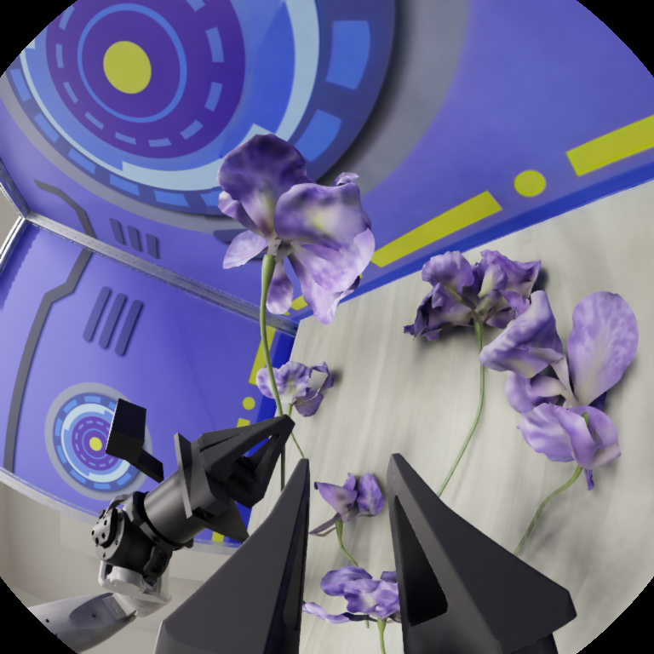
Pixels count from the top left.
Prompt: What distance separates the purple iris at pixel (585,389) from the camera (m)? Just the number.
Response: 0.119

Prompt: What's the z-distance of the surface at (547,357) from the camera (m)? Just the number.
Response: 0.128

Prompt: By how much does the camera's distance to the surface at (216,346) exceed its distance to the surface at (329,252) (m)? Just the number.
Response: 0.552

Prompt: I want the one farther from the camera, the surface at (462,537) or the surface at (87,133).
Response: surface at (87,133)

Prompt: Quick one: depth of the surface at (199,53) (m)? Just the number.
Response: 0.152

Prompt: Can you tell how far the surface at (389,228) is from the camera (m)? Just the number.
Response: 0.351

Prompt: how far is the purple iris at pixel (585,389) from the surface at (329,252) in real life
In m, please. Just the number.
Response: 0.181

